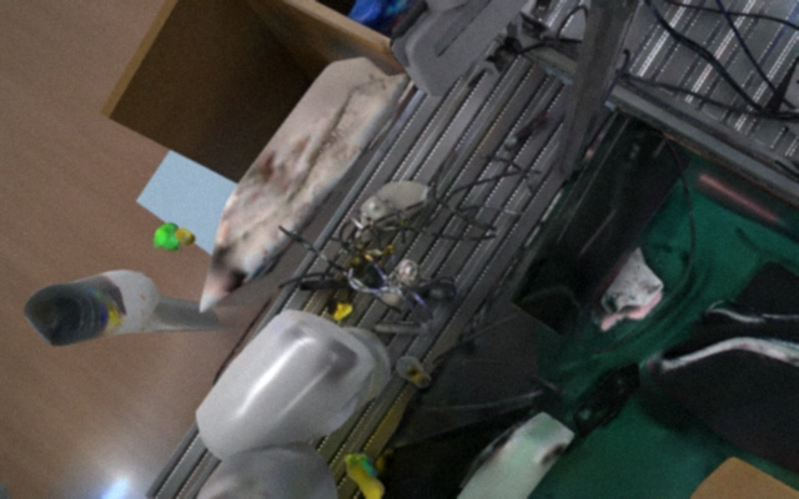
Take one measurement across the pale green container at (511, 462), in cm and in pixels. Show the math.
True size ≈ 7.8 cm
Opposite edges: (494, 449), (538, 483)
Size in the image = √((538 − 494)² + (483 − 449)²) = 56 px
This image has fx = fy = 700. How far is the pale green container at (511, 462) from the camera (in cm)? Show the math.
Distance = focal length × true size / size in the image = 700 × 7.8 / 56 = 97.5 cm
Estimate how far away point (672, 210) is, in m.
1.064
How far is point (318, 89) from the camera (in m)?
1.247
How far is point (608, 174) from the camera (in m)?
0.988
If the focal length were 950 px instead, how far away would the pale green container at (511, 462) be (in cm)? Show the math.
Distance = focal length × true size / size in the image = 950 × 7.8 / 56 = 132.3 cm
